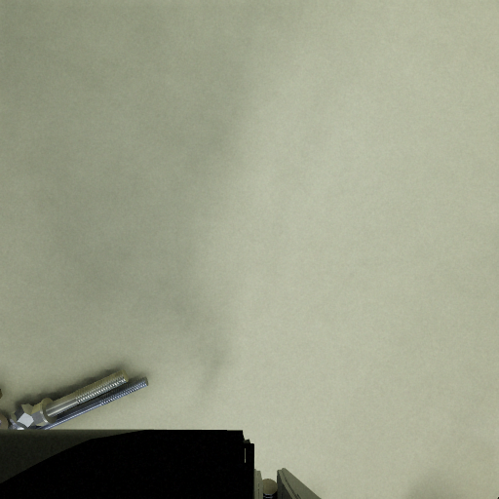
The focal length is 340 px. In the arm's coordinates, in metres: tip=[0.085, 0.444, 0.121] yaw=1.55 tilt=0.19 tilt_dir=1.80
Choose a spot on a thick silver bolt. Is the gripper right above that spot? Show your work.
Thick silver bolt: pixel (50, 409)
Where the gripper would land: (238, 357)
Offset right in the picture ≈ -0.082 m
Offset up in the picture ≈ -0.010 m
Picture right, in the arm's axes = (cos(yaw), sin(yaw)) = (cos(1.55), sin(1.55)) = (0.021, 1.000)
Picture up, in the arm's axes = (-sin(yaw), cos(yaw)) = (-1.000, 0.021)
Move = offset right × picture right + offset up × picture up = -0.082 × (0.021, 1.000) + (-0.010) × (-1.000, 0.021) = (0.008, -0.082) m
Target = tip + move = (0.085, 0.444) + (0.008, -0.082) = (0.093, 0.362) m
Length of the move = √(0.008² + (-0.082)²) = 0.082 m
Lined up (within 0.02 m)? 0.082 ≥ 0.02, so no
